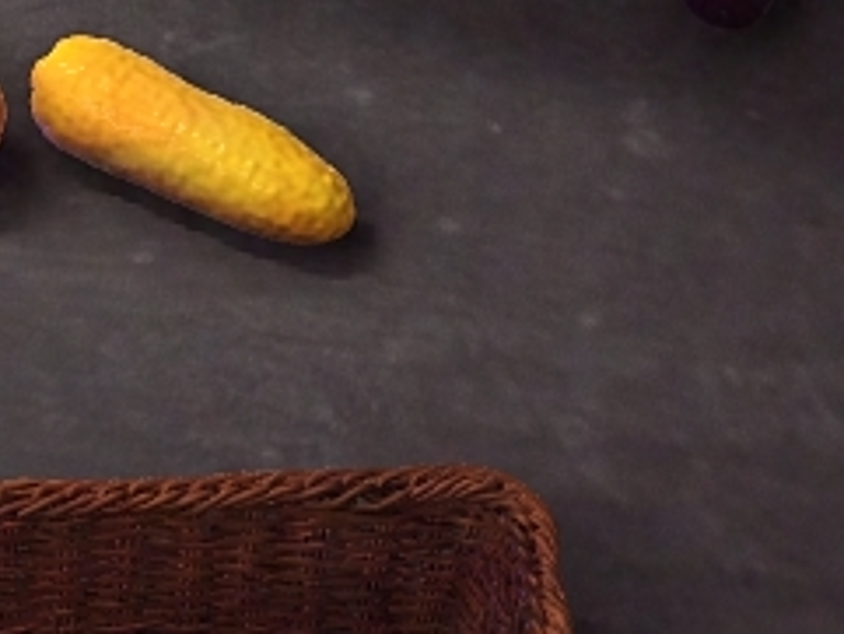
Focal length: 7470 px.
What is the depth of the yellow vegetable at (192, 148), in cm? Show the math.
Actual size ≈ 13.3 cm
Edges: (35, 70), (349, 227)
Size in the image = √((349 - 35)² + (227 - 70)²) = 351 px
Distance = focal length × actual size / size in the image = 7470 × 13.3 / 351 = 283.1 cm
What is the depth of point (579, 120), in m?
2.812
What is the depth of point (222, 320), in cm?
273.8
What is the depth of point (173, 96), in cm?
276.7
